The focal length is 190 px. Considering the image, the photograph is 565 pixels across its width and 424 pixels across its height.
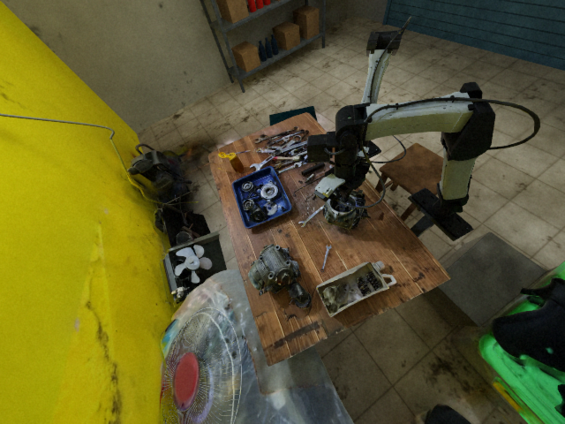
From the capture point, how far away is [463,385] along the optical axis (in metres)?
0.99

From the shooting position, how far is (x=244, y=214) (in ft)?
2.76

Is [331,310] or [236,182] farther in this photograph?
[236,182]

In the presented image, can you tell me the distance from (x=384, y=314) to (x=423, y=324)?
0.21 m

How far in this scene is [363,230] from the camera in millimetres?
728

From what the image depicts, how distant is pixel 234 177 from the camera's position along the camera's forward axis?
0.98 metres

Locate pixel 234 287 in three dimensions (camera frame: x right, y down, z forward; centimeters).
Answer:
(-23.3, 36.6, 91.1)

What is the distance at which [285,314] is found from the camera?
0.64 m

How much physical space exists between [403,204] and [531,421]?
117.2cm

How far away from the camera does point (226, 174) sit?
1.00 meters

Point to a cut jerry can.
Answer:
[346, 277]

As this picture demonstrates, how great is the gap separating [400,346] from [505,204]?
1289mm

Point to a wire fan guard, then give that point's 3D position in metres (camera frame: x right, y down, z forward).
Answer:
[189, 369], at (-0.335, 0.567, 0.677)

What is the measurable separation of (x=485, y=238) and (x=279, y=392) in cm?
134.3

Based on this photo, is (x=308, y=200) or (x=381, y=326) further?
(x=381, y=326)

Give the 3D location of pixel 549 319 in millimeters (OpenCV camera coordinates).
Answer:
(926, 372, 653)

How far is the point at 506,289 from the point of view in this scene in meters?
0.96

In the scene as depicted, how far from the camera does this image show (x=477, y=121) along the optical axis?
34.1 centimetres

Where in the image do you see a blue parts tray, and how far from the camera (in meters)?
(263, 175), 0.932 meters

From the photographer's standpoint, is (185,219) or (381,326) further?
(185,219)
